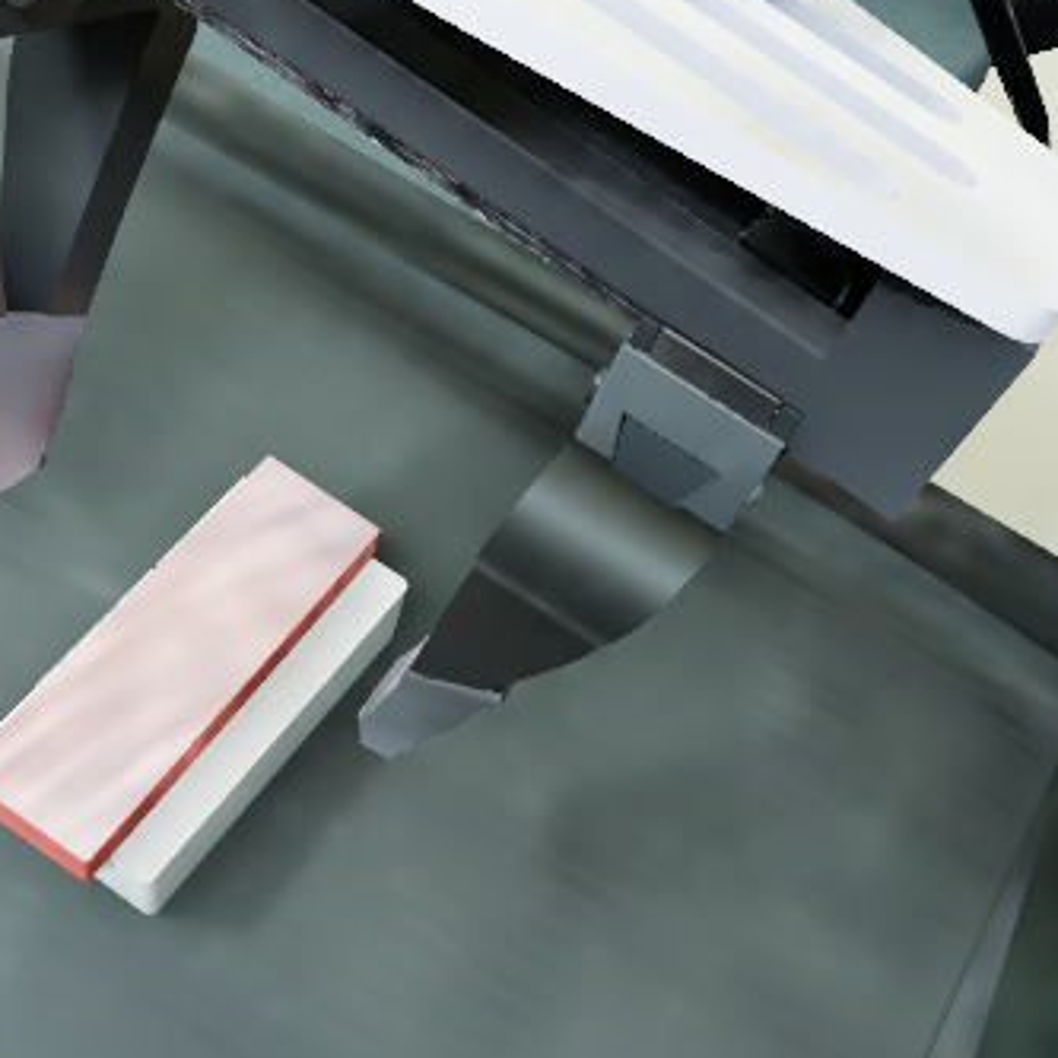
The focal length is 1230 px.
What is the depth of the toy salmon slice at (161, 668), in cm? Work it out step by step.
True size ~ 7.5 cm
Edge pixels: (19, 831), (319, 489)
Size in pixels = sqrt((319 - 19)**2 + (831 - 489)**2) = 455 px
Depth = focal length * true size / size in pixels = 1230 * 7.5 / 455 = 20.3 cm
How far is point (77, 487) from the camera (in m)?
0.246
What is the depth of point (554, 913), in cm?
23.1
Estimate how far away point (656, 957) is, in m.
0.232
